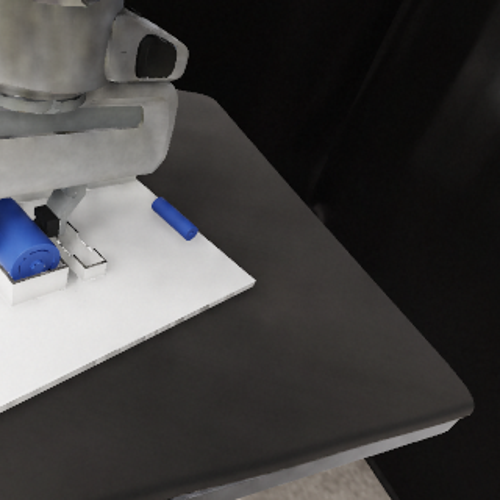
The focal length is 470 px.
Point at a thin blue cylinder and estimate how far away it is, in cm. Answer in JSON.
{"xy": [174, 214], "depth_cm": 41.5}
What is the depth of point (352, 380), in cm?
34.7
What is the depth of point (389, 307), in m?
0.440
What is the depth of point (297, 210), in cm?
53.9
